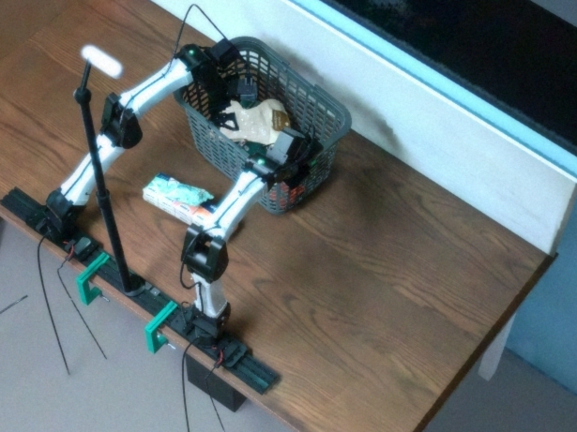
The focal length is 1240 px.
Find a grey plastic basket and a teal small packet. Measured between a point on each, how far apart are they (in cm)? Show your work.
Grey plastic basket: pixel (270, 56), depth ≈ 338.0 cm
Teal small packet: pixel (190, 200), depth ≈ 327.0 cm
Gap across the image ≈ 43.3 cm
Depth gap = 338.0 - 327.0 = 11.0 cm
Total distance = √(gap across the image² + depth gap²) = √(43.3² + 11.0²) = 44.7 cm
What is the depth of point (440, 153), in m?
3.425
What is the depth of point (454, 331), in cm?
327.2
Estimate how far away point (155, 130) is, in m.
3.520
